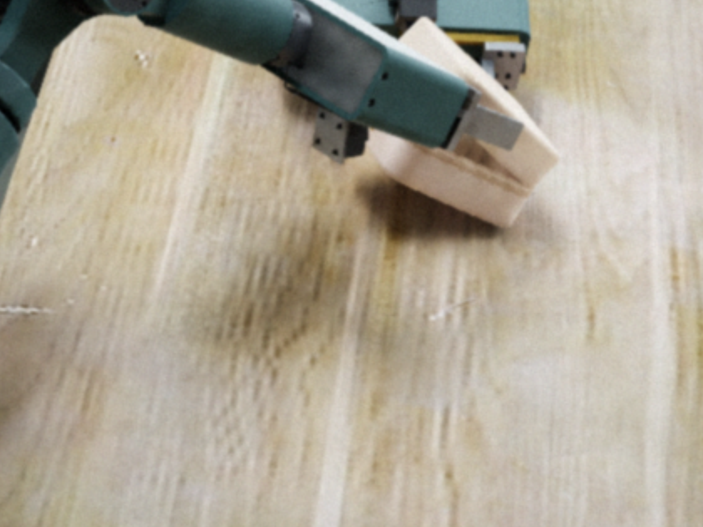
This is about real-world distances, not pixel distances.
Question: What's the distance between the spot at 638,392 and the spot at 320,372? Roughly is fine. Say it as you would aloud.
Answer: Eighteen centimetres

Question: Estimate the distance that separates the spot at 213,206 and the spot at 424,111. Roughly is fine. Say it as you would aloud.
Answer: Twenty-one centimetres

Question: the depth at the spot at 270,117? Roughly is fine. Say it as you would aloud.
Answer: Two hundred sixty-four centimetres

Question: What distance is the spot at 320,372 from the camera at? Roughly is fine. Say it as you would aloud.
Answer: Two hundred thirty-five centimetres

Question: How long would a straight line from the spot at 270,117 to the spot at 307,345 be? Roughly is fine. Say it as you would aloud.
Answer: Thirty centimetres

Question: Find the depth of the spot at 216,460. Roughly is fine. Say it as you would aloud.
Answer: Two hundred twenty-five centimetres

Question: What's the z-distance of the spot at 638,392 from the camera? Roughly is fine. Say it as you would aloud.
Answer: Two hundred thirty-seven centimetres

